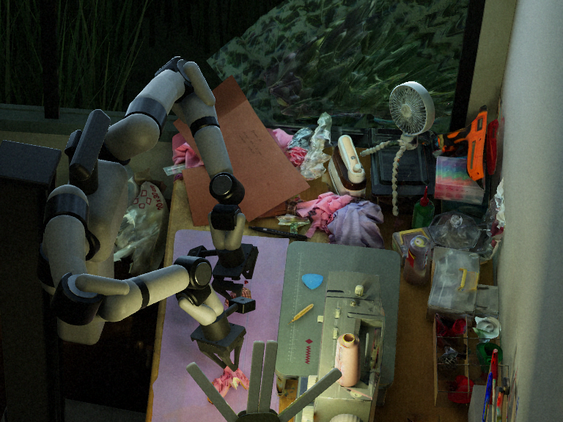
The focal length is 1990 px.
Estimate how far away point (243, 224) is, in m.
4.304
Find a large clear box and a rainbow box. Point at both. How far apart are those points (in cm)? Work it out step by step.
Large clear box: pixel (461, 275), depth ≈ 450.0 cm
Rainbow box: pixel (446, 183), depth ≈ 459.9 cm
Gap in the image plane ≈ 21.1 cm
Depth gap = 459.9 − 450.0 = 9.9 cm
Straight-line distance = √(gap in the image plane² + depth gap²) = √(21.1² + 9.9²) = 23.3 cm
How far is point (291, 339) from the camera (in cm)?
429.1
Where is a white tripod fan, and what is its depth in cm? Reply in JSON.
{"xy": [417, 121], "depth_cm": 458.4}
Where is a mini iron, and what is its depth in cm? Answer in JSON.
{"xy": [350, 170], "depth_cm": 466.0}
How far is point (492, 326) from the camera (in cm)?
440.4
